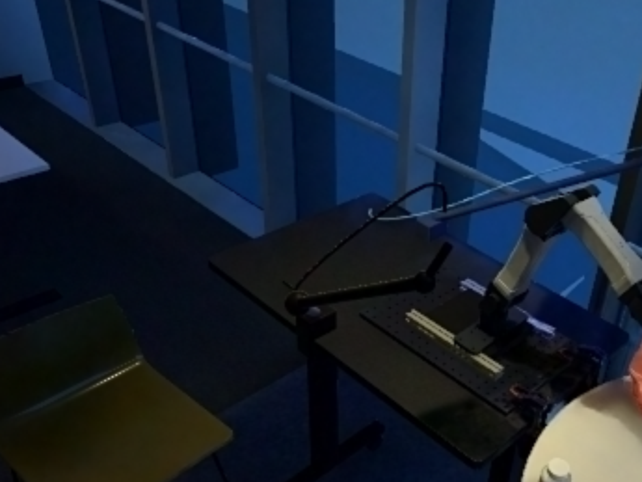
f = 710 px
**Question:** Estimate the camera's range to the bar stool at (69, 423). I need it in feet.
**Answer:** Its depth is about 6.4 ft.

**Question:** Depth ordering question: the point at (118, 455) in front of the point at (363, 205) relative to the camera?
**Answer:** yep

**Question:** the depth at the point at (363, 468) in feet?
**Answer:** Its depth is about 8.7 ft.

**Question:** what depth is the point at (529, 343) at
I need it in feet.
**Answer:** Roughly 5.2 ft.

**Question:** I'd like the distance from the camera to the point at (497, 293). I need it in feet.
**Answer:** Around 4.9 ft.

